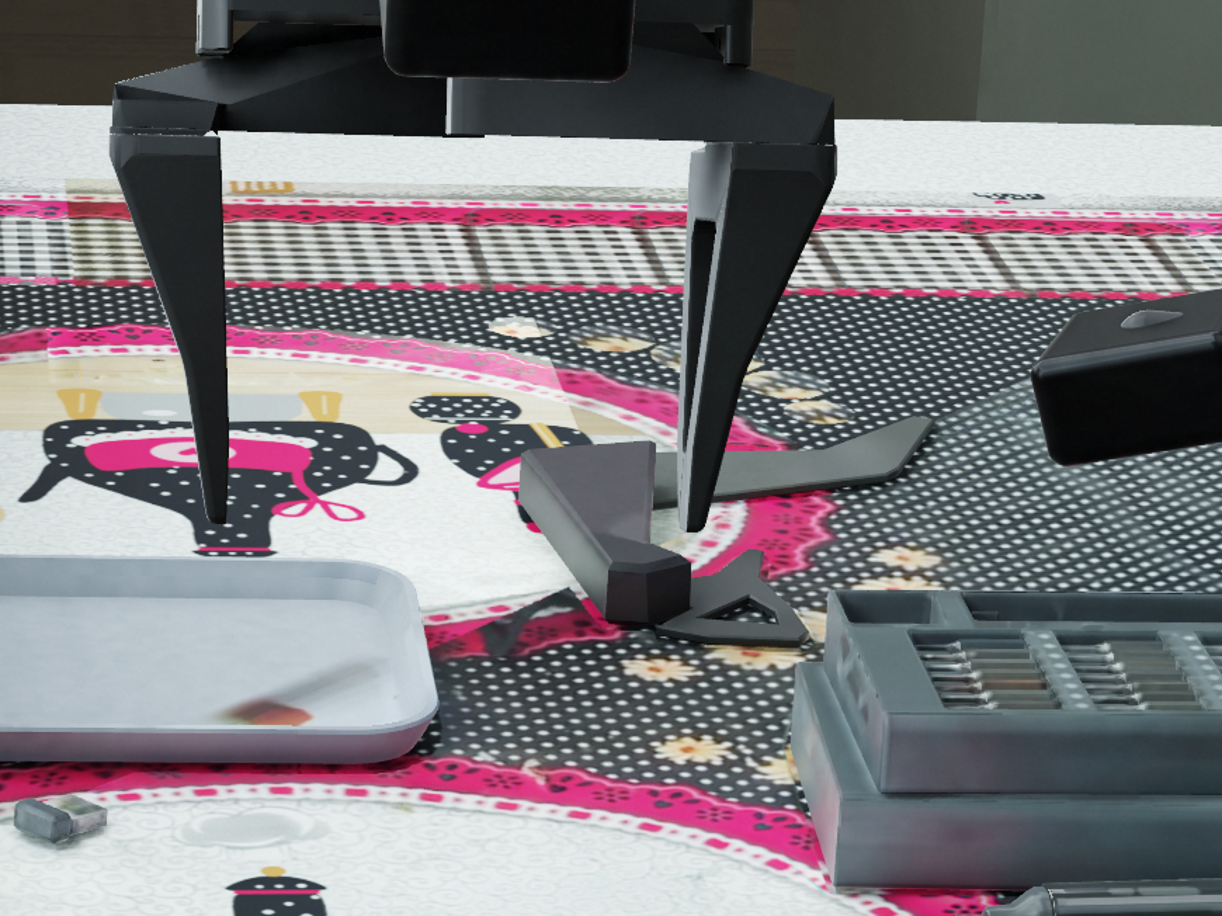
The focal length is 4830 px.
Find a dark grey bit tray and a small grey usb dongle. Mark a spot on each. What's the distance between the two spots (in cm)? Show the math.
Dark grey bit tray: at (1186, 676), depth ≈ 115.6 cm
Small grey usb dongle: at (66, 812), depth ≈ 113.6 cm
Difference across the image ≈ 26.8 cm
Depth difference = 115.6 - 113.6 = 2.0 cm
Distance = √(difference across the image² + depth difference²) = √(26.8² + 2.0²) = 26.9 cm
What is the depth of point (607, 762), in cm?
120.4
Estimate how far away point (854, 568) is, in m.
1.350
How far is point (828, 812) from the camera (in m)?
1.146
